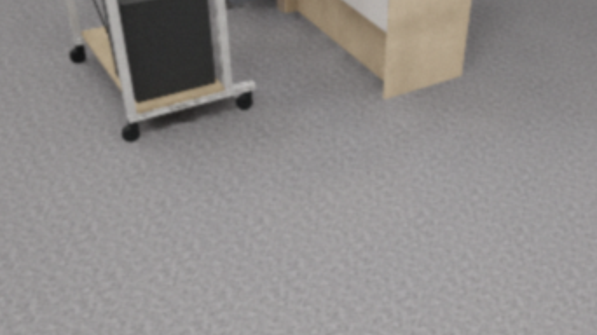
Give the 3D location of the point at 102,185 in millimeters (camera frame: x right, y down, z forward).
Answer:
(-437, 41, 1766)

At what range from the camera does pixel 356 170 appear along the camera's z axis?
5.889ft

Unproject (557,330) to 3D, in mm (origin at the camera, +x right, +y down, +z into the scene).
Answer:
(499, 316, 1377)

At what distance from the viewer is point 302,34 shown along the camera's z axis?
236.1cm

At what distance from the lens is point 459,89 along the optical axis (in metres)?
2.088

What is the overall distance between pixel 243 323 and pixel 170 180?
1.571 feet

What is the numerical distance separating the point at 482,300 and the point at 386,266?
0.695ft

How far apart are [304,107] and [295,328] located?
0.769m

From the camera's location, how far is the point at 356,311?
143.7 cm

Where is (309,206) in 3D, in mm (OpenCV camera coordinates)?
(28, 89, 1690)

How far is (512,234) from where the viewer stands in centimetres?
159.7

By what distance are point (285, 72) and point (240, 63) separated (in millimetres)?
140

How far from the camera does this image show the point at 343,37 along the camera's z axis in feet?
7.443

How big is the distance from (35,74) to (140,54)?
0.498 meters

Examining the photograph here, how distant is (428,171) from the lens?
70.23 inches

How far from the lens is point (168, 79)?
6.163 ft

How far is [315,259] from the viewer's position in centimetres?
155.6

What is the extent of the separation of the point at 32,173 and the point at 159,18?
459 mm
